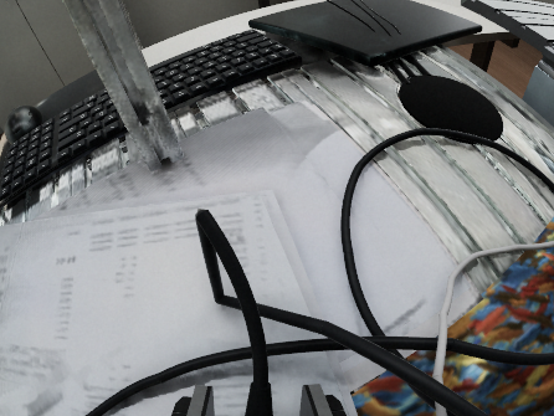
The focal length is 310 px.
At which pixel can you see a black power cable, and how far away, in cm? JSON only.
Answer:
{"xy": [432, 391], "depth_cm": 7.8}

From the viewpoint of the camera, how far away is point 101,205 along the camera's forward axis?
0.22 metres

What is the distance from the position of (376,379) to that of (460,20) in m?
0.54

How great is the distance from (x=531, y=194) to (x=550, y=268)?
6.8cm

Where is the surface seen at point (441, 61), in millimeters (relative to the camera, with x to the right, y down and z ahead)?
(203, -183, 324)

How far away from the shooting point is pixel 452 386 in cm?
13.0

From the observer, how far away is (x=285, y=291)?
0.17 m

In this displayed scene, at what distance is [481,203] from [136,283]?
24.3 centimetres

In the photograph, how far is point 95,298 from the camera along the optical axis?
0.17 metres

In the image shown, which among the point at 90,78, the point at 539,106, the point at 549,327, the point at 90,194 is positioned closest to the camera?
the point at 549,327

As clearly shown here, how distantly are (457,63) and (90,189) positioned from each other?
0.43 metres

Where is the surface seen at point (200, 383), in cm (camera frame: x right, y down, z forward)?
(-3.8, 8.9, 14.0)

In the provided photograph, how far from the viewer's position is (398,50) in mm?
301

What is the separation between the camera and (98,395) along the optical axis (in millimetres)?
135

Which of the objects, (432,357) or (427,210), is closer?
(432,357)

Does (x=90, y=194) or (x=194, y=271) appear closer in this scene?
(x=194, y=271)

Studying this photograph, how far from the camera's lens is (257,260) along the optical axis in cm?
17.9

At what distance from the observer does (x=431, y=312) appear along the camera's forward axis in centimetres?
15.5
